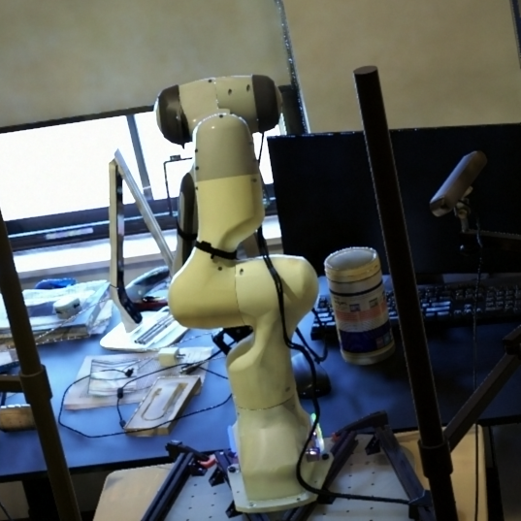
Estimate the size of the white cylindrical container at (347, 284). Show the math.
Real size ≈ 23.1 cm
Edges: (349, 248), (371, 363)
Size in the image = √((371 - 349)² + (363 - 248)²) = 117 px
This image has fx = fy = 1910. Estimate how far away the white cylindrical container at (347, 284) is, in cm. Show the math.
Distance from the camera = focal length × real size / size in the image = 1910 × 23.1 / 117 = 377.1 cm
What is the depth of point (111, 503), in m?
3.400
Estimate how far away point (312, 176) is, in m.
3.909
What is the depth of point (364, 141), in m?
3.841
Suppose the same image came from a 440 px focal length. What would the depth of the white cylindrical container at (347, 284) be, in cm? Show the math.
Distance from the camera = focal length × real size / size in the image = 440 × 23.1 / 117 = 86.9 cm
